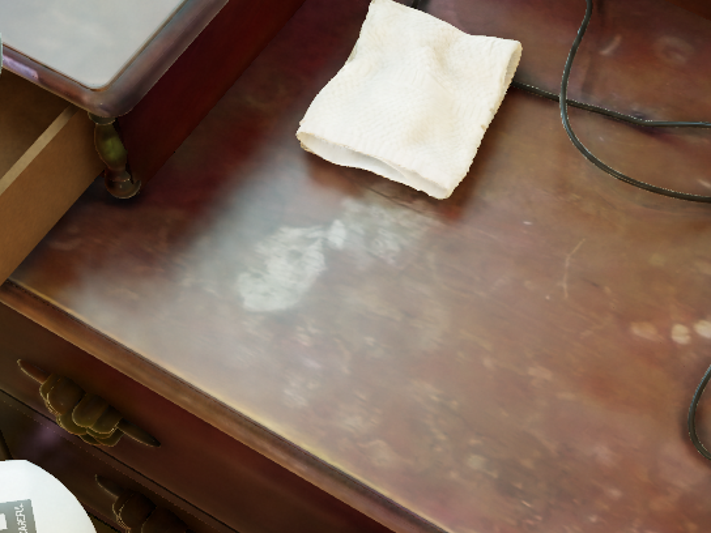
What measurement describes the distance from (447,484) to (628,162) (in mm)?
279

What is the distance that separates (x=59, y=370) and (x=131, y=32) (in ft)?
0.89

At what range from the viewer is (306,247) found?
1.36 metres

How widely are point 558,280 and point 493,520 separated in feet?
0.60

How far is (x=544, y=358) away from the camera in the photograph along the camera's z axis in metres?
1.30

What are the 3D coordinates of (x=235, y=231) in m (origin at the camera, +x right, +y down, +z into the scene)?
(-0.082, -0.024, 1.374)

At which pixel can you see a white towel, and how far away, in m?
(408, 86), 1.386 m

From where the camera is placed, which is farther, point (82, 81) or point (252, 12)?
point (252, 12)

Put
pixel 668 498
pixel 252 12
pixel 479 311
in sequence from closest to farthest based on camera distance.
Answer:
pixel 668 498
pixel 479 311
pixel 252 12

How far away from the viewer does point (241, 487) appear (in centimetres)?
140.9

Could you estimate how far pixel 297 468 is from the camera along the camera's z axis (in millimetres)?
1280

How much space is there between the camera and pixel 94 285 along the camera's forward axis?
135.5 cm

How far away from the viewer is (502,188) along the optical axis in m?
1.38

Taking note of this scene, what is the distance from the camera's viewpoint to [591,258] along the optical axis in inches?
53.03

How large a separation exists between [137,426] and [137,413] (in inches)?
0.93

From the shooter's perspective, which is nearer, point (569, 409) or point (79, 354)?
point (569, 409)

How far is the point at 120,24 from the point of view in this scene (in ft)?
4.34

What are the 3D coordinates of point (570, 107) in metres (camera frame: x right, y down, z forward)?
(0.153, -0.113, 1.418)
